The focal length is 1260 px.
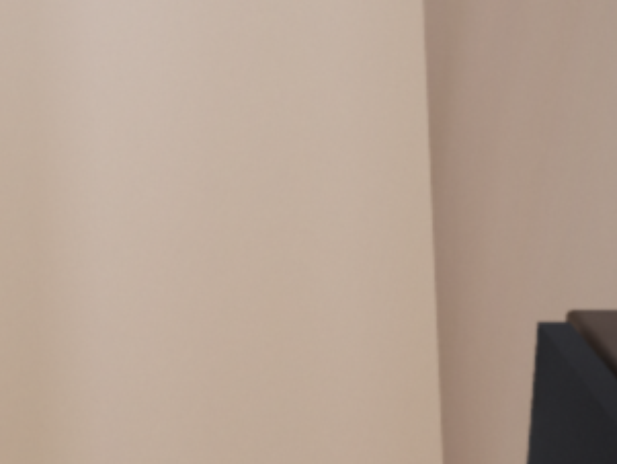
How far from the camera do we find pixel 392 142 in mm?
168

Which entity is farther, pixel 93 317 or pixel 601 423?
pixel 93 317

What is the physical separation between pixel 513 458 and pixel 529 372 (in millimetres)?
12

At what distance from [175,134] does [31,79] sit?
2.0 cm

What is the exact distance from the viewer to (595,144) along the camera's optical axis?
0.187 m

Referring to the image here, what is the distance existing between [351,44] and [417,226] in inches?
1.01

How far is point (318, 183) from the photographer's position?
16.7 centimetres

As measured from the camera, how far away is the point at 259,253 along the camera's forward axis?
165mm

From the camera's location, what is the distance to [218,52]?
167 mm

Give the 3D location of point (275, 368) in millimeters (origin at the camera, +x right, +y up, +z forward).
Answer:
(-4, -18, 164)

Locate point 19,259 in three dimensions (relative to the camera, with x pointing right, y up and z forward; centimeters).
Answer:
(-3.8, -0.4, 16.2)

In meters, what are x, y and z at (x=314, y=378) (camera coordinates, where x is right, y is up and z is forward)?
(0.001, -0.019, 0.165)

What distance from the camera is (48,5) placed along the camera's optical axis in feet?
0.540

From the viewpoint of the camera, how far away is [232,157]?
0.544 feet

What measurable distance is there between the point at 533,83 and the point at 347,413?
57 millimetres

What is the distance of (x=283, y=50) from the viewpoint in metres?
0.167

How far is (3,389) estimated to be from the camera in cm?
16.1

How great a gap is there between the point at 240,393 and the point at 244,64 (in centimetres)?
4.3
